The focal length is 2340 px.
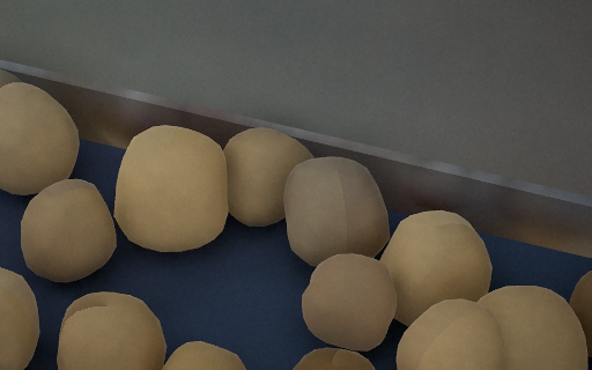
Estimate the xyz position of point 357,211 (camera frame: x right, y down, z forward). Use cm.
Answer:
(1.5, 0.6, 57.9)

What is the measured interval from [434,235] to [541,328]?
0.04 m

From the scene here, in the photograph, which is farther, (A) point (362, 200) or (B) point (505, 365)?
(A) point (362, 200)

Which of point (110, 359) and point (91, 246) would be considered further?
point (91, 246)

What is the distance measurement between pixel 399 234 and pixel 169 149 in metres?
0.06

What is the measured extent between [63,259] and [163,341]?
4.0cm

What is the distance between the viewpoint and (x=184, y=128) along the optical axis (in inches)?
23.42

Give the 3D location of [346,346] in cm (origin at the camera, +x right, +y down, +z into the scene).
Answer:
(1.2, 3.9, 56.6)

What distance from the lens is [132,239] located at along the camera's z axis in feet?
1.95

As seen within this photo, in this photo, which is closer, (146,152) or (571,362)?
(571,362)

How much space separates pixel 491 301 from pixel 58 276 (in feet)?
0.36

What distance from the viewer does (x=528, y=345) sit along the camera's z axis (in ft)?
1.78

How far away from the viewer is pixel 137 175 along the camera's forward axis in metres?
0.58

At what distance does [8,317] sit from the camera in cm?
54.6

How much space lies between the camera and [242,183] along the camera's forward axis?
1.948 ft

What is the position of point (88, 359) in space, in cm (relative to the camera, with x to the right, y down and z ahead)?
(-4.8, 4.0, 54.1)

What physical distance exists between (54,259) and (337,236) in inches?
2.74

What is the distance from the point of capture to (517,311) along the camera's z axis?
547mm

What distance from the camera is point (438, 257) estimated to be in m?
0.57

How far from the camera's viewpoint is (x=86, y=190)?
1.905 ft

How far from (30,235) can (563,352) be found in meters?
0.13
